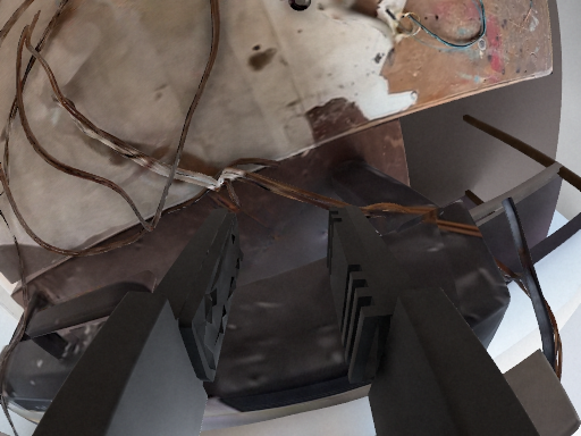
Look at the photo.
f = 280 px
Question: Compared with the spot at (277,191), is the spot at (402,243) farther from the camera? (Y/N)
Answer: N

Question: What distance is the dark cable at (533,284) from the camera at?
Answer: 10.0 cm

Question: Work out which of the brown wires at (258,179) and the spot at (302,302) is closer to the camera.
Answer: the spot at (302,302)

